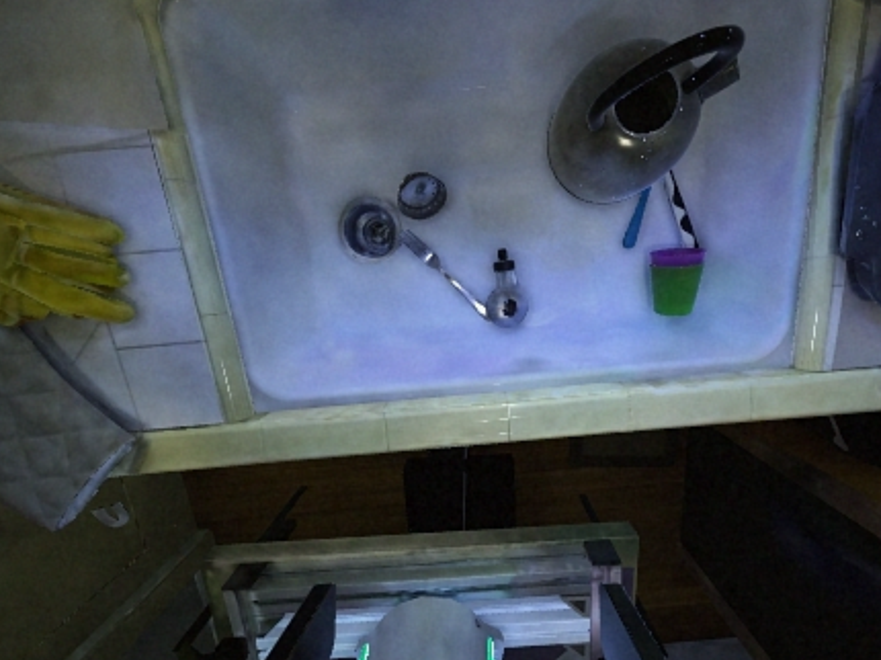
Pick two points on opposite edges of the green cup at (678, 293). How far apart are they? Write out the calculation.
Real span ≈ 8.1 cm
Edges: (676, 266), (680, 315)
Span in the image = √((680 − 676)² + (315 − 266)²) = 49 px
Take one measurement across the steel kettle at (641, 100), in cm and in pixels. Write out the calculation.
Real span ≈ 15.9 cm
Edges: (589, 61), (692, 137)
Span in the image = √((692 − 589)² + (137 − 61)²) = 128 px
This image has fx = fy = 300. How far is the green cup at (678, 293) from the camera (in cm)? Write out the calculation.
Depth = focal length × real span ÷ span in the image = 300 × 8.1 ÷ 49 = 49.6 cm
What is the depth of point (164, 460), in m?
0.385
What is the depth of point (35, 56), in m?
0.307
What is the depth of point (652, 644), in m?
0.077
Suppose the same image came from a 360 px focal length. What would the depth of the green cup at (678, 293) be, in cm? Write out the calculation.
Depth = focal length × real span ÷ span in the image = 360 × 8.1 ÷ 49 = 59.5 cm
